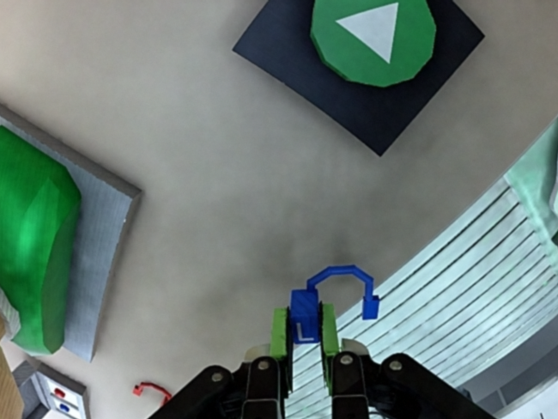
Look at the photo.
Is the grey case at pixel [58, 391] sitting left or right of the fingertips? Left
Would moving the gripper 3 cm in its pointing direction leave it still before the grey case? (yes/no) Yes
To aim at the grey case, must I shift up or down in what my camera sees? Down
